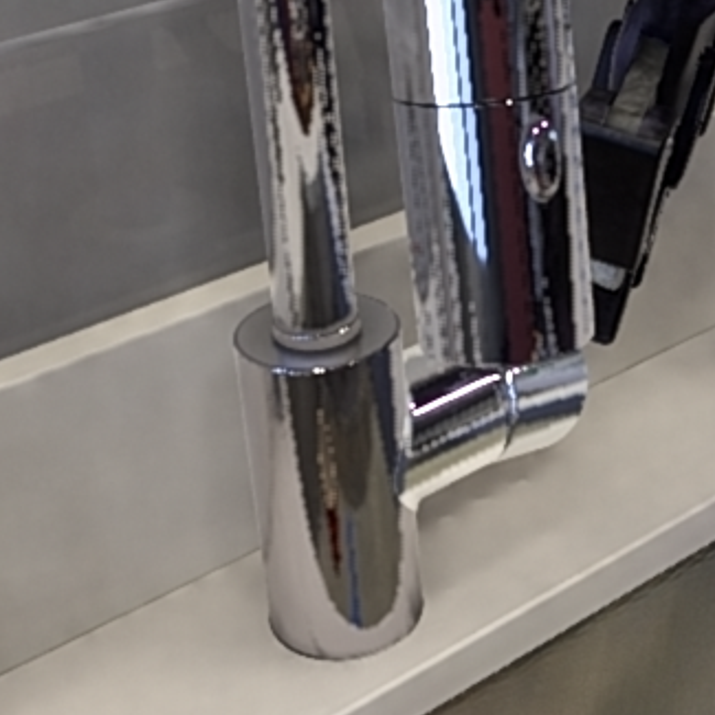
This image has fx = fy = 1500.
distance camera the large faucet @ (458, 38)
approx. 0.204 m
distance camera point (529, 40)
approx. 0.205 m
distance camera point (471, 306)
approx. 0.217 m
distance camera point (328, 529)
approx. 0.477 m
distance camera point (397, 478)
approx. 0.480 m
